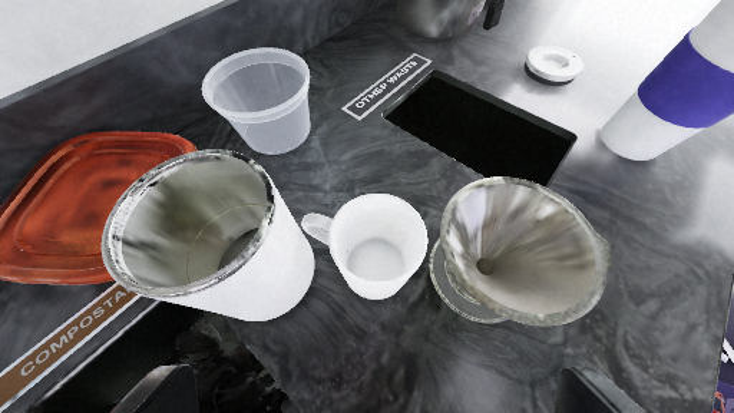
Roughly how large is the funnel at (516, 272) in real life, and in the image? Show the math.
Actual size ≈ 12.5 cm
Edge pixels: (501, 322), (543, 186)
Apparent size = √((543 − 501)² + (322 − 186)²) = 142 px
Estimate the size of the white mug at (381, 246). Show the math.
Actual size ≈ 7.2 cm
Edge pixels: (346, 203), (407, 279)
Apparent size = √((407 − 346)² + (279 − 203)²) = 97 px
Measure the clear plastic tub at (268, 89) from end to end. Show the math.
Actual size ≈ 11.1 cm
Edge pixels: (235, 127), (302, 60)
Apparent size = √((302 − 235)² + (127 − 60)²) = 95 px
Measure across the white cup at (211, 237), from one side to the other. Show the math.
Actual size ≈ 9.5 cm
Edge pixels: (195, 308), (232, 152)
Apparent size = √((232 − 195)² + (308 − 152)²) = 160 px
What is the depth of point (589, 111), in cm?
36.6
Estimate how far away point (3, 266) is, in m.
0.205
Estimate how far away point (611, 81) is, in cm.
39.8
